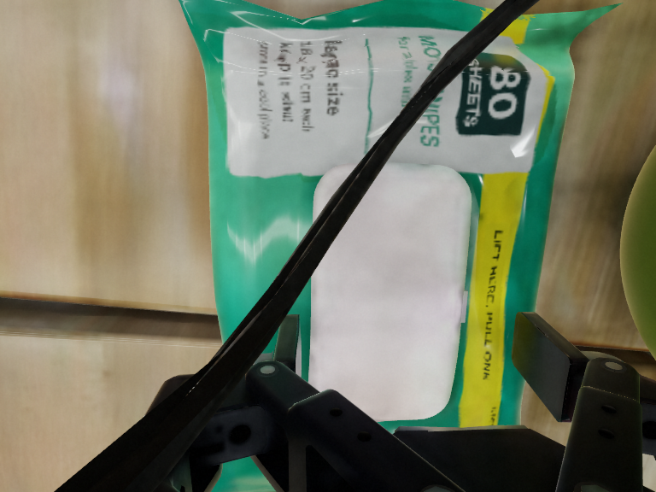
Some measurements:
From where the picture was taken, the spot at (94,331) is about 21.3 centimeters away.
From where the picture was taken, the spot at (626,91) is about 20.0 centimeters away.
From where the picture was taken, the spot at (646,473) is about 26.4 centimeters away.
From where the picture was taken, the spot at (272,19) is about 14.8 centimeters away.
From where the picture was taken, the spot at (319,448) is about 8.4 centimeters away.
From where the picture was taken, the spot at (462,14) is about 16.4 centimeters away.
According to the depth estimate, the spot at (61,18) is 17.3 centimeters from the camera.
